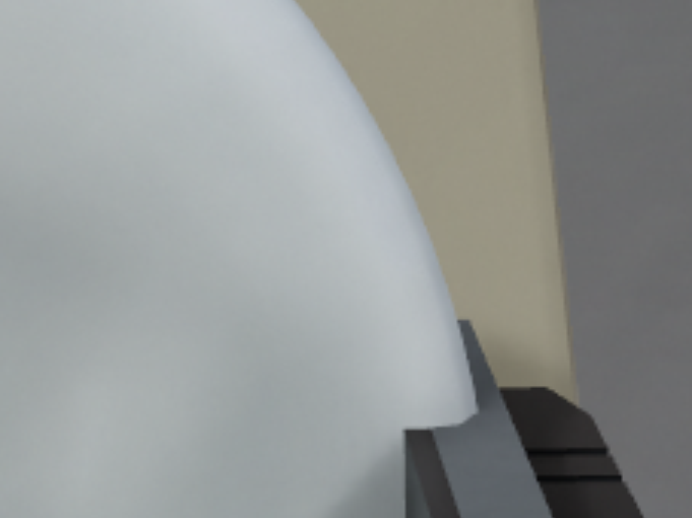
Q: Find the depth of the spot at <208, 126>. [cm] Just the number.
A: 13.8
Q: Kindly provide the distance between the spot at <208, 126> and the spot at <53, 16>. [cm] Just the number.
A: 1.2
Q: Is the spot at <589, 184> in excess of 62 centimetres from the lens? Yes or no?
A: Yes
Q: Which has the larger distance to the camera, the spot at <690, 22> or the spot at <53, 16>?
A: spot at <690, 22>
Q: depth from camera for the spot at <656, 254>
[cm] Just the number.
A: 120.9
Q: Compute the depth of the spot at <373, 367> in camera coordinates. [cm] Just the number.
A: 13.8
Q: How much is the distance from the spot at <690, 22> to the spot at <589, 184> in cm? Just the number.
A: 11.5
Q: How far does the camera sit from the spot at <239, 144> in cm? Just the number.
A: 13.8
